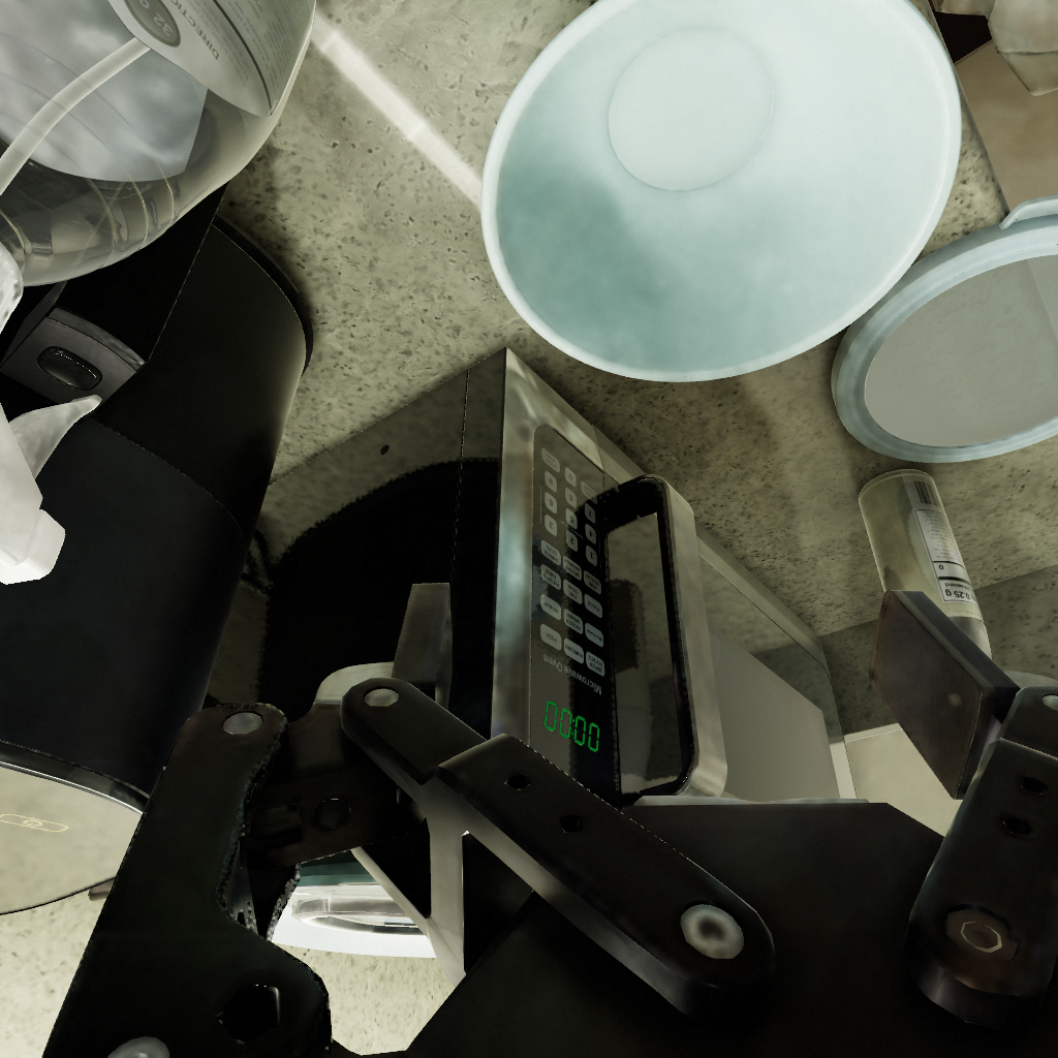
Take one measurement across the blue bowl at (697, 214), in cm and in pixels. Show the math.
Physical size ≈ 18.4 cm
Opposite edges: (480, 191), (951, 191)
Size in the image = 951 − 480 = 471 px
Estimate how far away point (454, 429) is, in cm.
47.1
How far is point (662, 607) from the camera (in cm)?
50.5
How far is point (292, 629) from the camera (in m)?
0.480
